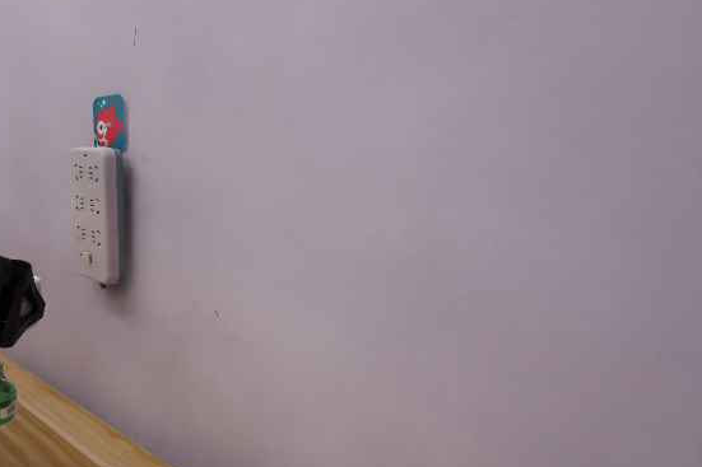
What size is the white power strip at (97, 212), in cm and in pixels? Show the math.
True size ≈ 17.6 cm
Opposite edges: (96, 147), (99, 284)
Size in pixels = √((99 − 96)² + (284 − 147)²) = 137 px
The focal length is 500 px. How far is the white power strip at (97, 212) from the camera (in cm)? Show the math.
Distance from the camera = focal length × true size / size in pixels = 500 × 17.6 / 137 = 64.2 cm
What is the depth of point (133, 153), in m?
0.649
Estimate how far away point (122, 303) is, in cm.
68.6
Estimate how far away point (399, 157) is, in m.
0.422
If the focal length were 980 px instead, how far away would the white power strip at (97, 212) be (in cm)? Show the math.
Distance from the camera = focal length × true size / size in pixels = 980 × 17.6 / 137 = 125.9 cm
